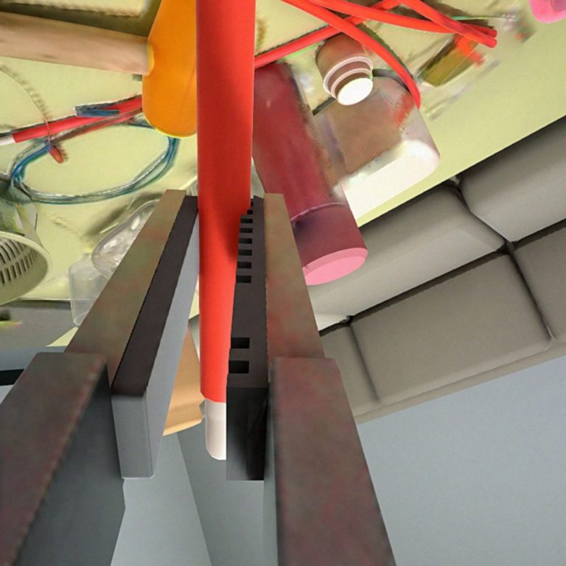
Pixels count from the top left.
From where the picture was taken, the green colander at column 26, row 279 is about 61.9 cm away.
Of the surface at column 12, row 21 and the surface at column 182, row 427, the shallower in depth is the surface at column 12, row 21.
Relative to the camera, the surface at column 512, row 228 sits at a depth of 168.4 cm.
